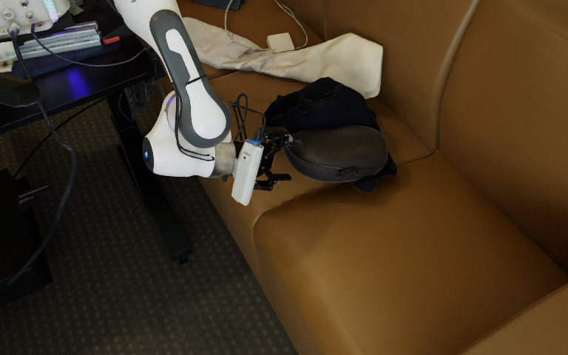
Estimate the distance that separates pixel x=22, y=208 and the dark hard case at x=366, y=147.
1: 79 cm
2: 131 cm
1
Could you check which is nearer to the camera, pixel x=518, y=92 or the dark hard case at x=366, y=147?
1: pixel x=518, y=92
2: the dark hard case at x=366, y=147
1
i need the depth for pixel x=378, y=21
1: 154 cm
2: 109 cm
1
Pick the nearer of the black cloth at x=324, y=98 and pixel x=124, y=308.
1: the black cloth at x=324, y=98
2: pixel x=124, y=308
1
